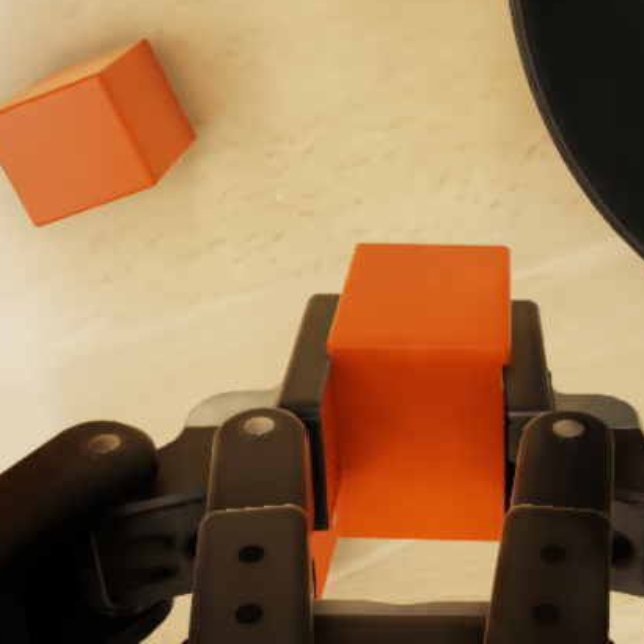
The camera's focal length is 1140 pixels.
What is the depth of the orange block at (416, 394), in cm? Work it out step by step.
True span ≈ 4.9 cm
Opposite edges: (413, 538), (421, 243)
Span in the image = √((421 − 413)² + (538 − 243)²) = 295 px
Depth = focal length × true span / span in the image = 1140 × 4.9 / 295 = 18.9 cm
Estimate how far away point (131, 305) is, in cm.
31.0
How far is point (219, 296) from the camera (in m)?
0.306
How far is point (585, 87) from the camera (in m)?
0.227
